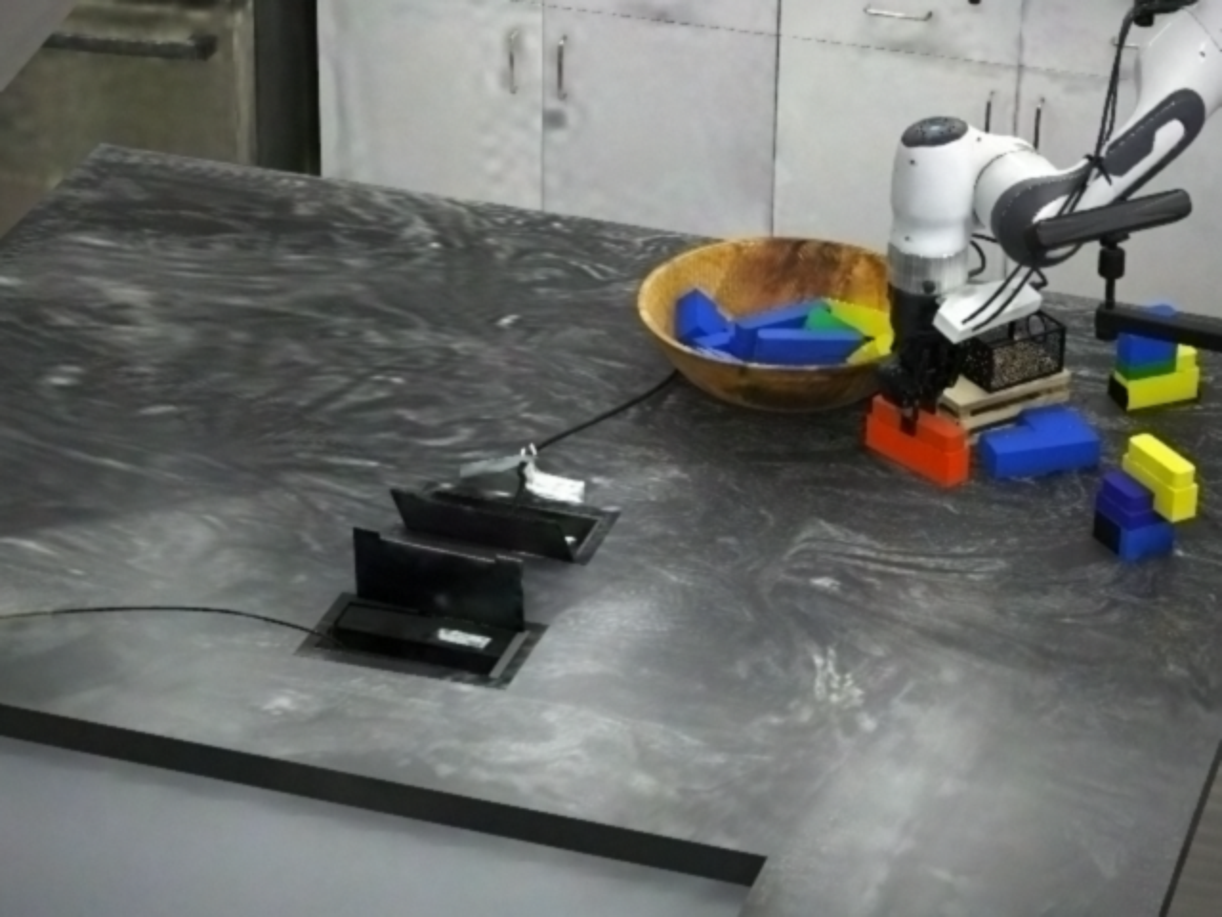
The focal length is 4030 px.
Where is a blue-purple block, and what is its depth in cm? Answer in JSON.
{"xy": [1133, 499], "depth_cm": 435.6}
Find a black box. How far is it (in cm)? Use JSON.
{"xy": [375, 640], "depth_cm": 424.2}
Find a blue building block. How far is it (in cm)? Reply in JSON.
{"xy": [1037, 446], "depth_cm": 455.1}
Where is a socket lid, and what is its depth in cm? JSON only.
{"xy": [447, 579], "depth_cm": 422.7}
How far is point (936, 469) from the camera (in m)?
4.391
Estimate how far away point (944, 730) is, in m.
4.077
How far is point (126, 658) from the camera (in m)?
4.167
